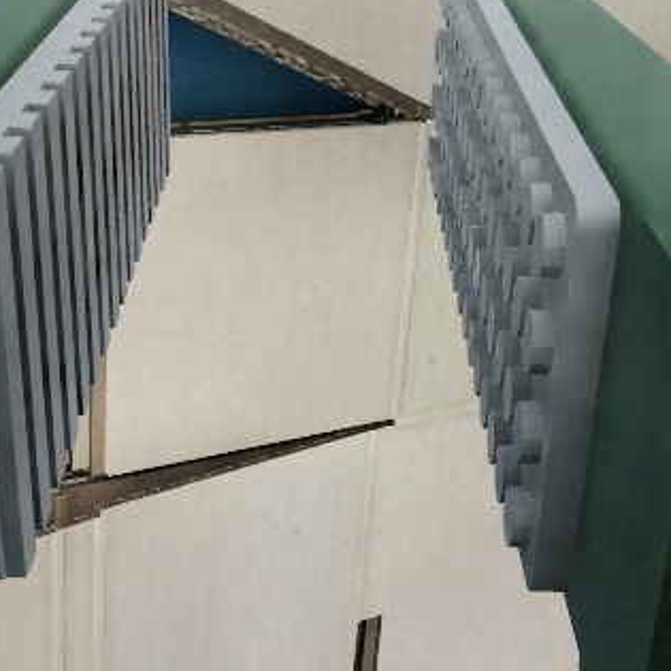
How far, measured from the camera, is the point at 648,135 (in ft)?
0.206

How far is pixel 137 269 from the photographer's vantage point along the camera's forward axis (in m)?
0.175

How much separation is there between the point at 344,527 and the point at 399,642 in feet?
0.104

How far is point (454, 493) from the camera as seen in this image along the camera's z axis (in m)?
0.225

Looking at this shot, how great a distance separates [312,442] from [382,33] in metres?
0.067

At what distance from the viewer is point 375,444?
8.28 inches

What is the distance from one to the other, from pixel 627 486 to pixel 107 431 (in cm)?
13.6

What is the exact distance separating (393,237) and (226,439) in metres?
0.041

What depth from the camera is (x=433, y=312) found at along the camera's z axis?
0.682ft

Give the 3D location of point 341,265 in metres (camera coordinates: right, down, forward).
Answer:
(0.001, -0.011, 0.194)

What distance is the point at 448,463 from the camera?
222mm

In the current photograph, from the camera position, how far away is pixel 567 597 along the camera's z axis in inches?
2.58

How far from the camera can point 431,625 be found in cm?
23.4

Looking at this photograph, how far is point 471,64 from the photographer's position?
0.292ft

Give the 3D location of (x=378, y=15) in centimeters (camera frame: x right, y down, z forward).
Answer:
(0.6, -4.6, 18.1)

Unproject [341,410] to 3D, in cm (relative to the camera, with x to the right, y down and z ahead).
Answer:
(0.1, 1.2, 20.4)

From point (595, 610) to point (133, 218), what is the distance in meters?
0.054
